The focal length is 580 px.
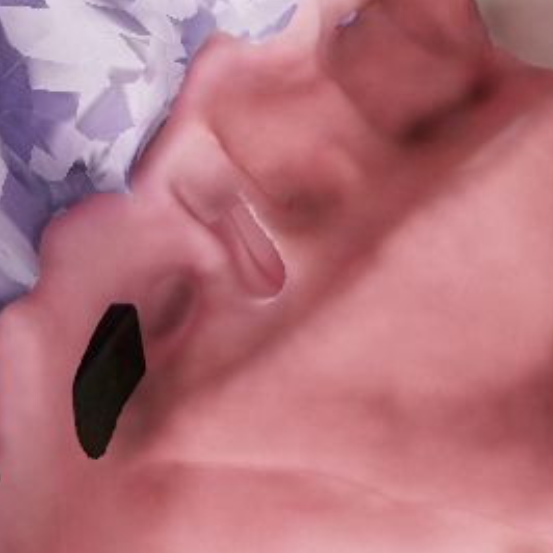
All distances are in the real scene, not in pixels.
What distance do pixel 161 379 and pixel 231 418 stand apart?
0.015 meters

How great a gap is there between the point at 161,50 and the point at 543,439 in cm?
8.2

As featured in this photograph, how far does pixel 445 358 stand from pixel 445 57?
0.085 m

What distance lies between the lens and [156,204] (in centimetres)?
9.4

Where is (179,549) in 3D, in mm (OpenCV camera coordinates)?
(-14, 41, 94)

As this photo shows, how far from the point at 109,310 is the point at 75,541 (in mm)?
29

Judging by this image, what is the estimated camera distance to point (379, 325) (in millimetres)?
77

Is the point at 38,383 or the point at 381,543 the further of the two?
the point at 381,543

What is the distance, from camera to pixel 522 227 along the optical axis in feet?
0.258

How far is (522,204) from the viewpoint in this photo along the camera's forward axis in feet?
0.256

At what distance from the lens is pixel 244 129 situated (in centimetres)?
10.3

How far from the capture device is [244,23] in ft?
0.337

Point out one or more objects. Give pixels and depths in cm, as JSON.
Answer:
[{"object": "pink cloth", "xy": [364, 381], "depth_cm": 7.9}]

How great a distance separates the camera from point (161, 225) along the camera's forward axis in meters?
0.094

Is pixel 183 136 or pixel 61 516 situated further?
pixel 183 136

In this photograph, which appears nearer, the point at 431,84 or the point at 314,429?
the point at 314,429

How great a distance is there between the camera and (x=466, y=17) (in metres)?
0.139

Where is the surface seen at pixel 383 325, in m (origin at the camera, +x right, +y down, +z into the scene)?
(0.014, 0.006, 0.077)
